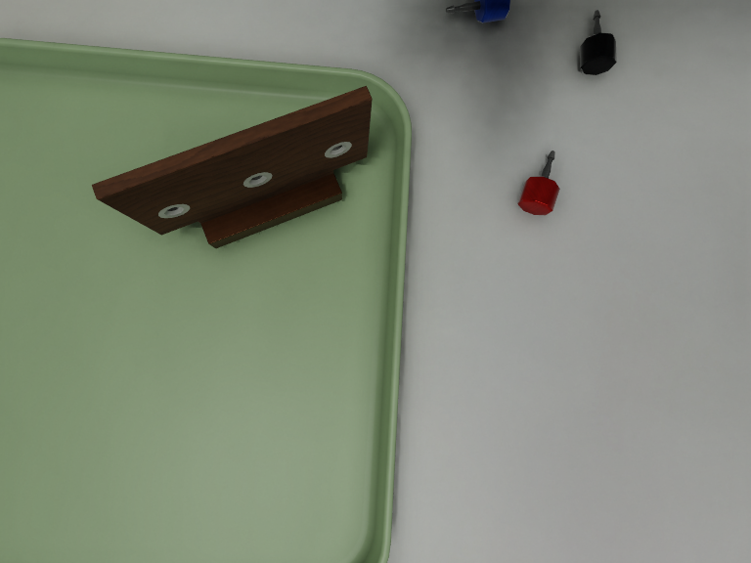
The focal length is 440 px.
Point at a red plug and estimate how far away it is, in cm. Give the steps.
Position in the image: (542, 189)
Edges: (532, 213), (554, 150)
Apparent size = sqrt((554 - 532)**2 + (213 - 150)**2) = 67 px
Physical size ~ 3.6 cm
Distance from the camera = focal length * physical size / apparent size = 440 * 3.6 / 67 = 23.6 cm
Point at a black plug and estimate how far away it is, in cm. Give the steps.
Position in the image: (600, 54)
Edges: (598, 10), (598, 74)
Apparent size = 74 - 10 = 64 px
Physical size ~ 3.5 cm
Distance from the camera = focal length * physical size / apparent size = 440 * 3.5 / 64 = 24.1 cm
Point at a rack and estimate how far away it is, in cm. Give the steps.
Position in the image: (246, 166)
Edges: (138, 222), (368, 139)
Apparent size = sqrt((368 - 138)**2 + (222 - 139)**2) = 245 px
Physical size ~ 10.5 cm
Distance from the camera = focal length * physical size / apparent size = 440 * 10.5 / 245 = 18.9 cm
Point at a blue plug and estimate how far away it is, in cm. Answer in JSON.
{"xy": [494, 13], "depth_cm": 24.4}
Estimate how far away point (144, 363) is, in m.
0.219
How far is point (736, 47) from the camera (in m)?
0.264
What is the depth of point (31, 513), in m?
0.207
